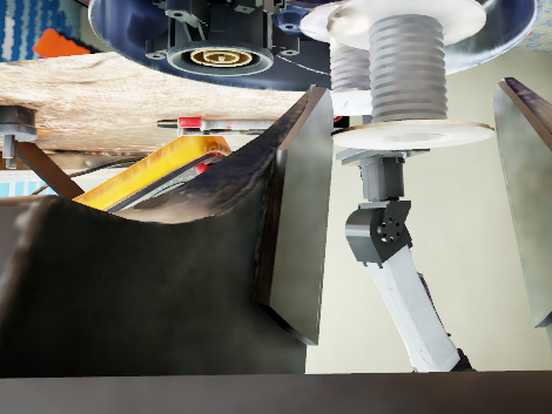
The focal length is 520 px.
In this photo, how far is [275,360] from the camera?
0.10 m

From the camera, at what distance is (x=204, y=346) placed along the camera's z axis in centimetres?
7.1

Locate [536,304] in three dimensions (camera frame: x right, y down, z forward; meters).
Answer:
(0.059, 0.022, 0.114)

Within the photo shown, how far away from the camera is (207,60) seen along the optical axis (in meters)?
0.19

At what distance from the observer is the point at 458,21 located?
0.14m

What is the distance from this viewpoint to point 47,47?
249 millimetres

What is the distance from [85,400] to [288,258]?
0.219 feet

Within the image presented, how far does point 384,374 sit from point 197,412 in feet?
0.04

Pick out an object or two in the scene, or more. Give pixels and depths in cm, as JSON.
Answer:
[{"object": "black kettle base connector", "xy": [243, 28], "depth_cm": 17.3}, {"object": "white solder spool", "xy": [369, 22], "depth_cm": 14.8}]

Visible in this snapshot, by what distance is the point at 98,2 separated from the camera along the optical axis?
0.15 meters

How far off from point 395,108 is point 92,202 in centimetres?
41.1

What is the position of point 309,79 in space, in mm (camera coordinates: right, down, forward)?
(18, -65, 254)

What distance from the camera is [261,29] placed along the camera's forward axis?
0.586 feet

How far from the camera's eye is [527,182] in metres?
0.11
